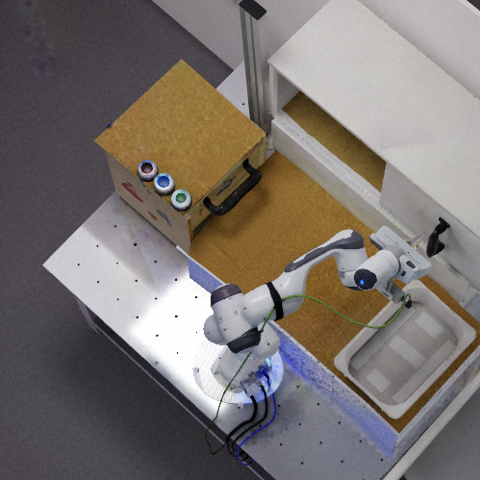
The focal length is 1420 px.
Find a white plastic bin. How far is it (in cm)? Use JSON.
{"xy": [431, 340], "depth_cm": 481.1}
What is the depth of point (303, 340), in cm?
479.6
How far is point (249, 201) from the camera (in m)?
4.95
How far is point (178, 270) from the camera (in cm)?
507.3
